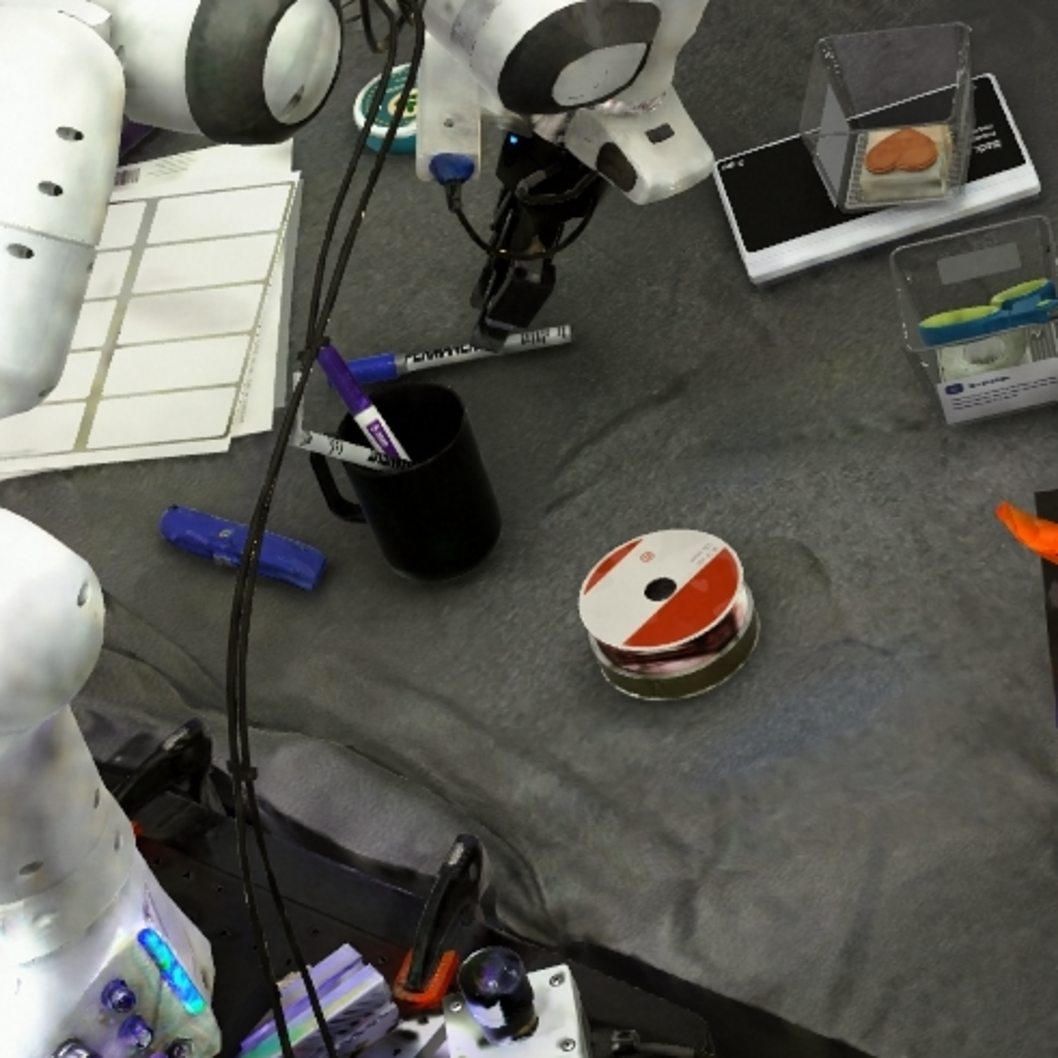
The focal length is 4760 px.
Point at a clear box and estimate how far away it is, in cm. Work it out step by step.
Location: (858, 115)
Opposite edges: (879, 30), (896, 208)
Apparent span = sqrt((896 - 879)^2 + (208 - 30)^2) = 179 px
Physical span ≈ 11.7 cm
Distance = focal length * physical span / apparent span = 4760 * 11.7 / 179 = 311.1 cm
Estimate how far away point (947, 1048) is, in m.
2.556
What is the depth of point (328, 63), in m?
2.451
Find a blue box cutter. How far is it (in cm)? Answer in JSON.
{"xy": [175, 524], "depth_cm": 304.0}
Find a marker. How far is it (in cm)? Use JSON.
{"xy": [462, 350], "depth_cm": 307.8}
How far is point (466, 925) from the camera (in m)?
2.725
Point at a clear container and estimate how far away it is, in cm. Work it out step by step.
Location: (957, 380)
Opposite edges: (969, 230), (996, 417)
Apparent span = sqrt((996 - 969)^2 + (417 - 230)^2) = 189 px
Physical span ≈ 11.8 cm
Distance = focal length * physical span / apparent span = 4760 * 11.8 / 189 = 297.2 cm
